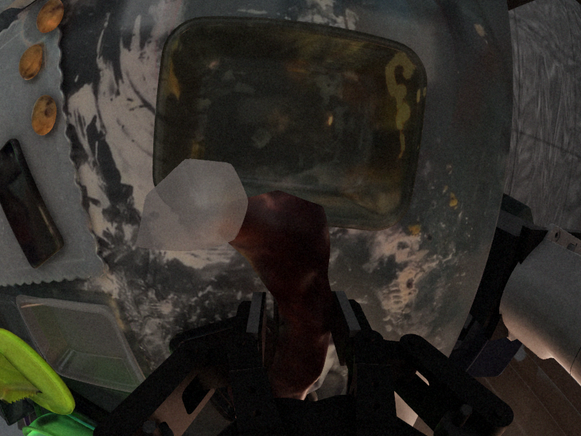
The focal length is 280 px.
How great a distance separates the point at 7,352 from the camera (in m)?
0.24

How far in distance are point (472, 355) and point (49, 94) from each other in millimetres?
1238

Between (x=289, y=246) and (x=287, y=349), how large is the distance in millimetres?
60

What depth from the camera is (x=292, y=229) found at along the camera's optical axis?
0.412 feet

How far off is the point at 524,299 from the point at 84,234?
522 millimetres

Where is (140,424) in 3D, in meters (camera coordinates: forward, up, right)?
(0.059, -0.061, -0.044)

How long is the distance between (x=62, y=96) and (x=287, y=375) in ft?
1.05

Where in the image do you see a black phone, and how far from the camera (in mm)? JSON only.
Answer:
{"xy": [20, 212], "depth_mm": 222}

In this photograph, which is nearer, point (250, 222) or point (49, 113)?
point (250, 222)

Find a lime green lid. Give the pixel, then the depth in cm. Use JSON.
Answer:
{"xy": [35, 373], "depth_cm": 25.4}

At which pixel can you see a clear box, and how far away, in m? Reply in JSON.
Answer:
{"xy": [62, 335], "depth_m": 0.285}

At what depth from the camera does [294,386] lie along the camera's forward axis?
13.9cm

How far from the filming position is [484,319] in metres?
0.33

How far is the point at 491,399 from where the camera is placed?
0.213ft

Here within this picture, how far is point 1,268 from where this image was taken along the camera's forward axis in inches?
9.84

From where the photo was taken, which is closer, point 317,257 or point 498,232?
point 317,257

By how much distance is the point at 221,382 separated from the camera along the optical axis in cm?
9.9

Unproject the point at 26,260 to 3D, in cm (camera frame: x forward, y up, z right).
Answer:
(24.9, -5.4, -34.1)

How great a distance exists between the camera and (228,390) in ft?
0.51
